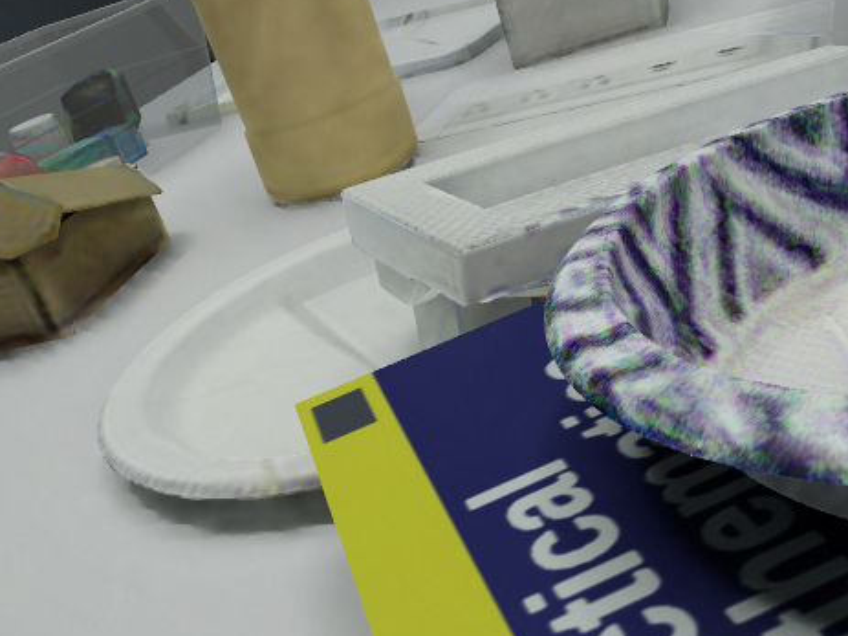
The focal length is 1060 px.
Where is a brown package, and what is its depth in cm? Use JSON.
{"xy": [48, 275], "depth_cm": 52.4}
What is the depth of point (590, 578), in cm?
17.9
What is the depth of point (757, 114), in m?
0.40
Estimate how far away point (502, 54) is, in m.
0.80
